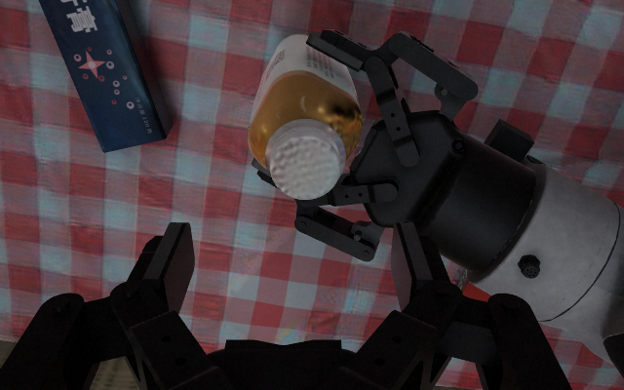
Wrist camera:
Relative to my gripper, is the dark blue box at (102, 80) on the left or the right?

left

Before grasping, in my camera's picture, do I need to go up or down to point straight at the spot at (458, 97)?

up

For the fingers to point straight at the spot at (278, 141), how much horizontal and vertical travel is needed in metres? Positive means right and down.

[-0.009, -0.013]

does the gripper's pointing line pass within 0.05 m of the spot at (221, 93)
Yes or no?

no

Forward distance along the gripper's pointing direction, fingertips to the dark blue box at (102, 80) in metres?

0.207

Camera view: the spot at (458, 97) left or right of the gripper?

right

